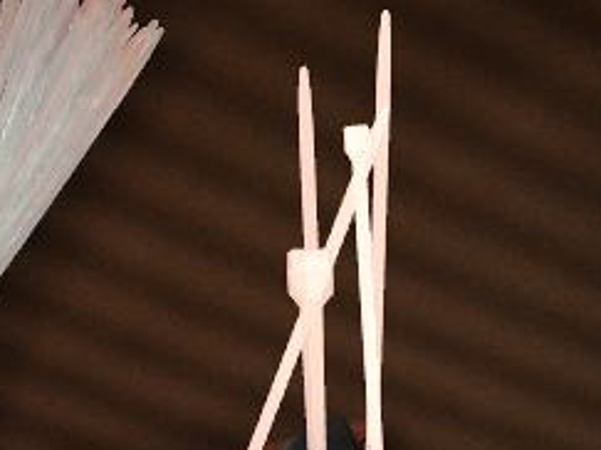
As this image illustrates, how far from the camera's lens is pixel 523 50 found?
0.123m

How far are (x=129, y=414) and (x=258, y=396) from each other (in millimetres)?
24

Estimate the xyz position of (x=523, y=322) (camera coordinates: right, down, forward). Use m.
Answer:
(0.039, 0.017, 0.138)

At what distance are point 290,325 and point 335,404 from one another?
0.018m

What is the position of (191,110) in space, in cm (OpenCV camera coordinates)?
(-1.8, -1.9, 12.8)

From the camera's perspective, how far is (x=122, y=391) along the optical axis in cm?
14.5

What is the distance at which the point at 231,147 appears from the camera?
0.130m

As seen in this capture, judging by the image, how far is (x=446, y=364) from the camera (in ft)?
0.463

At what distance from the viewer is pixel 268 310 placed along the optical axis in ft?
0.455

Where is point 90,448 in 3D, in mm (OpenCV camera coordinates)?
(-39, 42, 149)

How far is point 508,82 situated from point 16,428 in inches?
4.24

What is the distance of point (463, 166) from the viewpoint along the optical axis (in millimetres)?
129

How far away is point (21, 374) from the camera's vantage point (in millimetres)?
144

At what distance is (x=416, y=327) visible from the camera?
0.139m

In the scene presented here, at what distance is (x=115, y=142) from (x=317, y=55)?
0.036 meters

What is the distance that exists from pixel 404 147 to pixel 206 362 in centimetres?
5.2

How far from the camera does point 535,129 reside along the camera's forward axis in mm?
127
